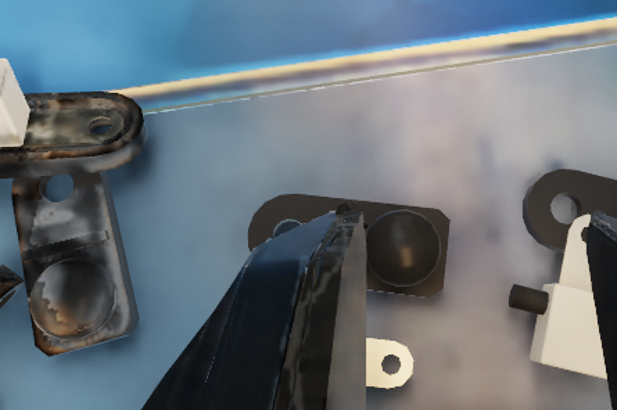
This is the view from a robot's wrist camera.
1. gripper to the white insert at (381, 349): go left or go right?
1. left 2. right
1. left
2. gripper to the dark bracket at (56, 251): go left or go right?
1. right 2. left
2. left
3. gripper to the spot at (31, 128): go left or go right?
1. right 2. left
2. left
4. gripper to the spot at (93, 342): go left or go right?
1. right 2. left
2. left
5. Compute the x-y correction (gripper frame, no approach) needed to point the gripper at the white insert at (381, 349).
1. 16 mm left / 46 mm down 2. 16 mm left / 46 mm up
1. 16 mm left / 46 mm down
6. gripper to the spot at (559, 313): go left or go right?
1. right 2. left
1. right
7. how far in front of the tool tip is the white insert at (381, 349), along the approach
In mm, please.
22 mm.
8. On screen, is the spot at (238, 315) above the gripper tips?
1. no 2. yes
1. no
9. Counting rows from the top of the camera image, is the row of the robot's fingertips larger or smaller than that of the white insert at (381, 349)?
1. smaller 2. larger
1. smaller
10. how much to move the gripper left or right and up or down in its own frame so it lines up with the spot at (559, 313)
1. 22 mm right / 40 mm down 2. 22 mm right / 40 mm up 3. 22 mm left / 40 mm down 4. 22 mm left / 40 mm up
1. 22 mm right / 40 mm down
